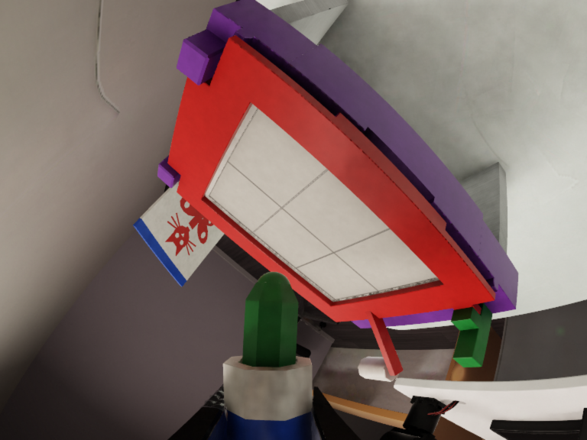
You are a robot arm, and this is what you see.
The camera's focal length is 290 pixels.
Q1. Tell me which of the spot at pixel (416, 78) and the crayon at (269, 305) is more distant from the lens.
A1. The spot at pixel (416, 78)

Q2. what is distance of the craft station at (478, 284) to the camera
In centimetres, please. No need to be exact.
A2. 11 cm

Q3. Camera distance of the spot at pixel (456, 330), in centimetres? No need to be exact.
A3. 158 cm

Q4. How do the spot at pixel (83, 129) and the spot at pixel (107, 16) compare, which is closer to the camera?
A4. The spot at pixel (107, 16)

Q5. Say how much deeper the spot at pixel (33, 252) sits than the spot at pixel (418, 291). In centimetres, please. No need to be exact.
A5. 63 cm

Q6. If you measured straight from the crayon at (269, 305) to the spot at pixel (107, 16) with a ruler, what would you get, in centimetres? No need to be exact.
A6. 65 cm

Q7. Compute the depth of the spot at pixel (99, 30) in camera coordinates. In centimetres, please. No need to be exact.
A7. 42 cm

